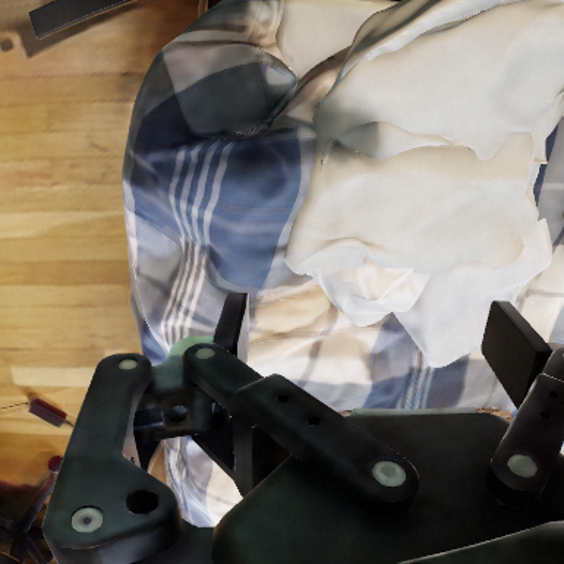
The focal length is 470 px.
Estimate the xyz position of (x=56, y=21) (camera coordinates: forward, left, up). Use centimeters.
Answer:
(72.8, 41.7, 49.9)

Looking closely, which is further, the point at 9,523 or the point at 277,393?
the point at 9,523

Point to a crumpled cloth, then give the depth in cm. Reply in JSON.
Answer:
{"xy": [397, 110], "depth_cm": 31.5}

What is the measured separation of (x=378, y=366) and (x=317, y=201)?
8.89 inches

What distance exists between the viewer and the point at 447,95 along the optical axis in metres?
0.309

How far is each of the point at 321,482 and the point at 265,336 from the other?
368mm

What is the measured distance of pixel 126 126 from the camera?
38.06 inches

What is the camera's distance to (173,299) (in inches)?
18.17

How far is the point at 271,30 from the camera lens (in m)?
0.371

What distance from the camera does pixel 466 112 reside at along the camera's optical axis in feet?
1.043

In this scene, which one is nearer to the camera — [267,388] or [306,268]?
[267,388]

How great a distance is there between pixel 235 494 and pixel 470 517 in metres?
0.552

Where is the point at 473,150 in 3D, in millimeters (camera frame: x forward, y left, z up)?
(338, -149, 104)

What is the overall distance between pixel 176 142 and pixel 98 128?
2.444 ft

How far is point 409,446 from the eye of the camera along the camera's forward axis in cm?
8.8

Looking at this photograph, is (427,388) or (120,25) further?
(120,25)

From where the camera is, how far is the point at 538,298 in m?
0.518

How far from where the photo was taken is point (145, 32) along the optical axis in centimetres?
88.8
